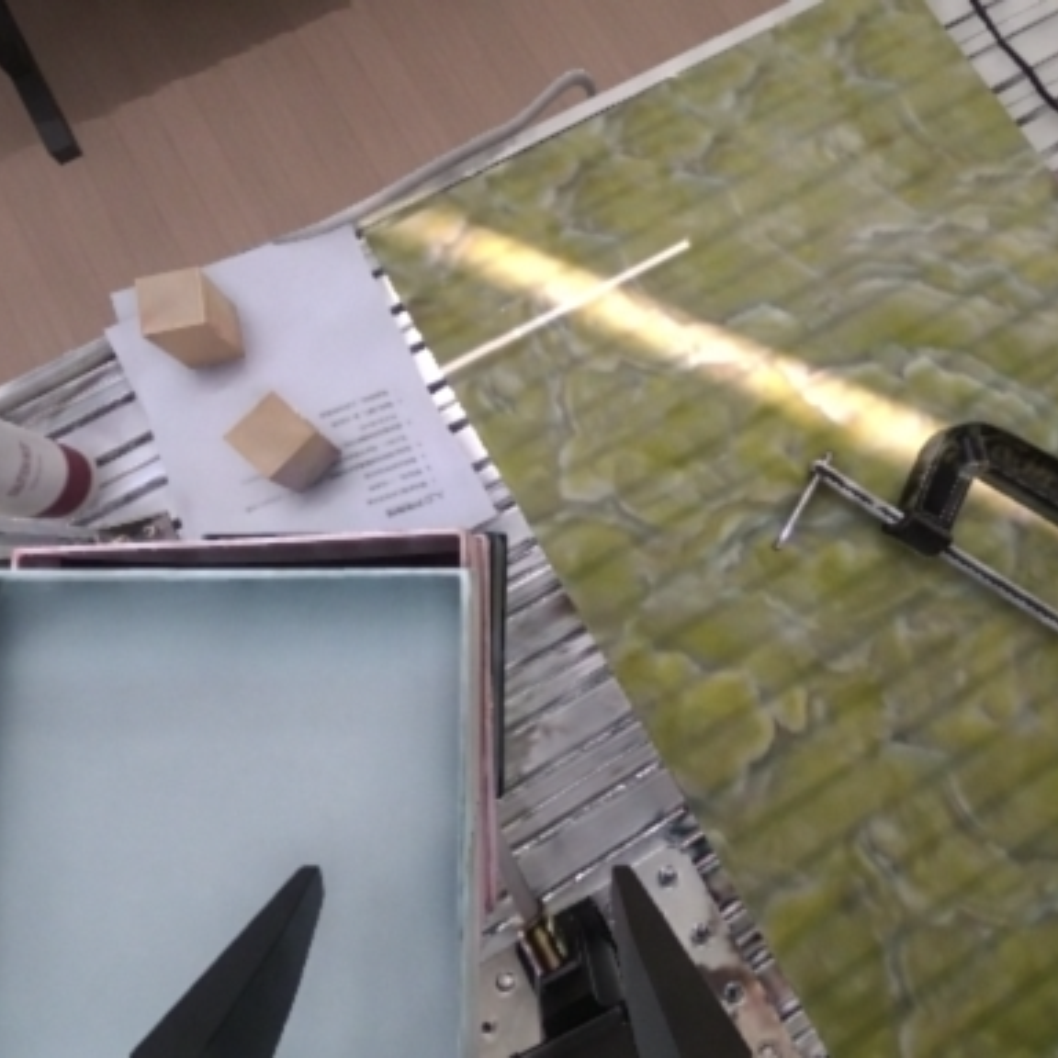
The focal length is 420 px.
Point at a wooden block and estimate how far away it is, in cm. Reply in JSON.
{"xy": [274, 450], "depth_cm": 30.1}
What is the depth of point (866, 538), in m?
0.357
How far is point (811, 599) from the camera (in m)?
0.350
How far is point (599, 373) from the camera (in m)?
0.370
